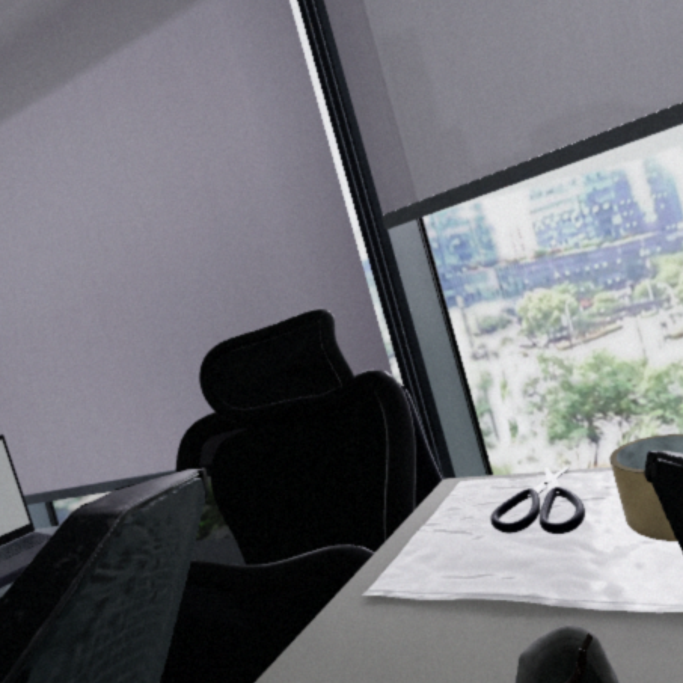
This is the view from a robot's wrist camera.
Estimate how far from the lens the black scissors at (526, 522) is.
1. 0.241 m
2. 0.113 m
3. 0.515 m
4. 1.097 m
3

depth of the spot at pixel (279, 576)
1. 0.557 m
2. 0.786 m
2

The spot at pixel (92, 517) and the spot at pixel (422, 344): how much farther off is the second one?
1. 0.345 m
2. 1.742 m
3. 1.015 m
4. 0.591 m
3

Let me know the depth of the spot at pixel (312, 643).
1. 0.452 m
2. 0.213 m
1

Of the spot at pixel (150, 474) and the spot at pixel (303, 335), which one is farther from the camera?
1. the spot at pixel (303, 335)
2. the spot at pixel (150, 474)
2

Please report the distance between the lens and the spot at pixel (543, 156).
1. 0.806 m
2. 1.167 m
1

